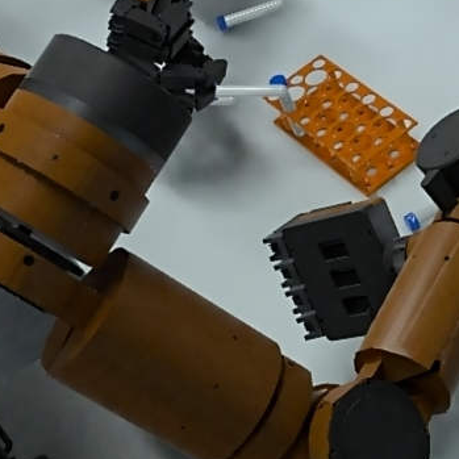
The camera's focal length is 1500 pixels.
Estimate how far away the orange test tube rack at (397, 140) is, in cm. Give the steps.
Physical size ~ 11.2 cm
Opposite edges: (316, 157), (370, 88)
Size in the image = sqrt((370 - 316)**2 + (157 - 88)**2) = 88 px
Depth = focal length * physical size / size in the image = 1500 * 11.2 / 88 = 190.9 cm
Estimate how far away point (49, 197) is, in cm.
104.4
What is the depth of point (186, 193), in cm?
191.0
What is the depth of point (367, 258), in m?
1.436
